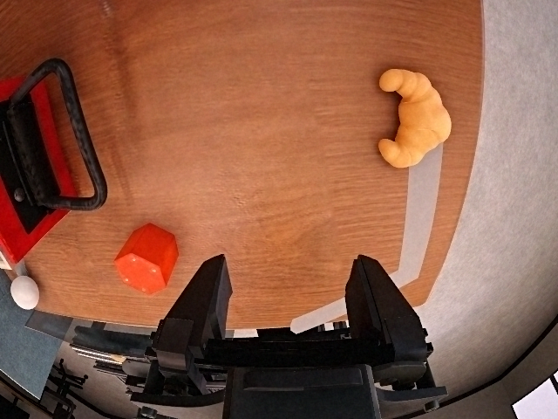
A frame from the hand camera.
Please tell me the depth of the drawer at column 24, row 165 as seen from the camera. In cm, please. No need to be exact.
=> ~11 cm
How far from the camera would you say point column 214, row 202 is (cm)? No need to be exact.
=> ~18 cm
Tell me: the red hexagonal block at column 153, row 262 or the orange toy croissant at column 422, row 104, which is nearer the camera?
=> the orange toy croissant
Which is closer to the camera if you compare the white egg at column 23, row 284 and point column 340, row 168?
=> point column 340, row 168
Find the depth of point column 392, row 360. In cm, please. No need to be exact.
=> ~6 cm
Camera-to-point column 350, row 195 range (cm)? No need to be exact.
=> ~18 cm
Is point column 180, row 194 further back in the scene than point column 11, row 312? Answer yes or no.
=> no
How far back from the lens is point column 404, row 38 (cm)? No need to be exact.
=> ~13 cm
